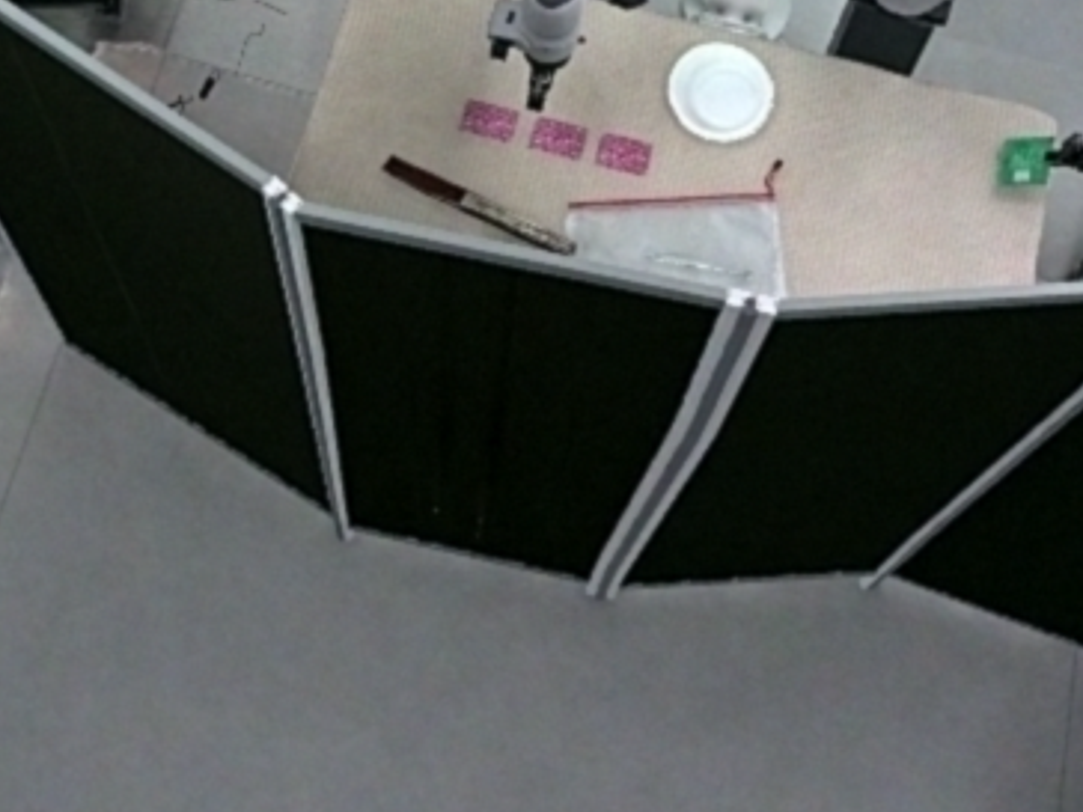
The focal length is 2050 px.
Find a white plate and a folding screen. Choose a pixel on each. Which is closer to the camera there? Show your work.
White plate: pixel (736, 87), depth ≈ 332.7 cm
Folding screen: pixel (1007, 471), depth ≈ 298.0 cm
Comparison: 298.0 < 332.7
Closer: folding screen
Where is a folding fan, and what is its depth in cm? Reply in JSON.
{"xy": [566, 248], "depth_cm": 316.2}
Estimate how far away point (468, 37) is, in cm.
329.8
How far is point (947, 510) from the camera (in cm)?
320.1
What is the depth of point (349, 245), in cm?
217.5
